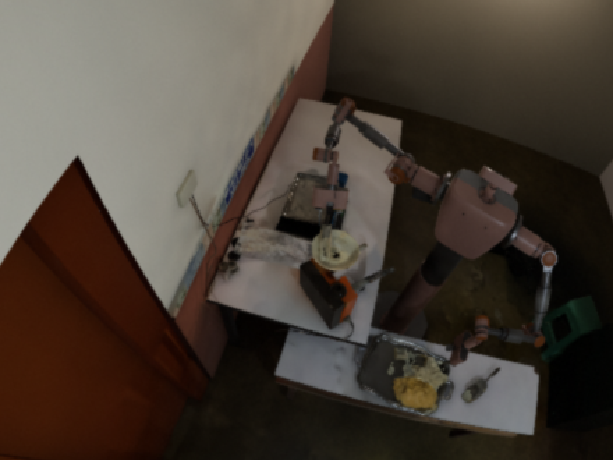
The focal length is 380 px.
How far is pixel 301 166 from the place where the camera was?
2277 mm

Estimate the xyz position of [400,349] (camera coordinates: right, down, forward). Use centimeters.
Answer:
(49.8, 61.3, 185.0)

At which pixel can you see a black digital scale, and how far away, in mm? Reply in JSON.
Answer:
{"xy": [314, 229], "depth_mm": 1918}

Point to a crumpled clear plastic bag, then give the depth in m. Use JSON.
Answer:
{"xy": [259, 248], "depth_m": 1.868}

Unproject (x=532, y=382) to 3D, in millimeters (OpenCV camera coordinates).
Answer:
(1321, 851, 1770)

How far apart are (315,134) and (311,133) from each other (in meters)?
0.030

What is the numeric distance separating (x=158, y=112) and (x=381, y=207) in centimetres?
147.2

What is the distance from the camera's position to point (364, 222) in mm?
2060

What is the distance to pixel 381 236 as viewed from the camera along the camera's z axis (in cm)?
201.3

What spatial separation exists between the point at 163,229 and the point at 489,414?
5.962 feet

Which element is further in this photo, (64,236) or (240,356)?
(240,356)

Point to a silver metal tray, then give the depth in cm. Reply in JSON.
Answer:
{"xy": [375, 365], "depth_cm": 179.6}

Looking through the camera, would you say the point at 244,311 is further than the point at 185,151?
Yes

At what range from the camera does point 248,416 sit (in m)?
2.220

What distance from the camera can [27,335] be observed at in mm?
722

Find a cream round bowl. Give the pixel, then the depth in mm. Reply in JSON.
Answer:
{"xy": [343, 247], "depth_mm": 1623}

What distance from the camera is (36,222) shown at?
598mm

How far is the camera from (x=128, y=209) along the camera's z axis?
0.916 meters

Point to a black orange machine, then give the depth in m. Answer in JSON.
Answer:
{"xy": [318, 279], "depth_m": 1.585}

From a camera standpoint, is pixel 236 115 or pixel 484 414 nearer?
pixel 236 115

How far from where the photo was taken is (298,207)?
1.945m

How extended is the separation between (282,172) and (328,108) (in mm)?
752
